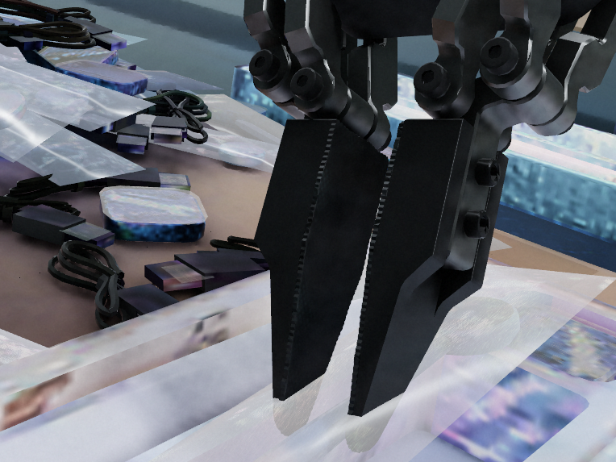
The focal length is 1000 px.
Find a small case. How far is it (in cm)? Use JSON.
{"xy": [145, 214], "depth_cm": 38.2}
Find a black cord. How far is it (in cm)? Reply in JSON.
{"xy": [141, 305], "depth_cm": 31.0}
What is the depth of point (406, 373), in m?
0.183
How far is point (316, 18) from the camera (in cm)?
20.2
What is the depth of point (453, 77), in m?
0.182
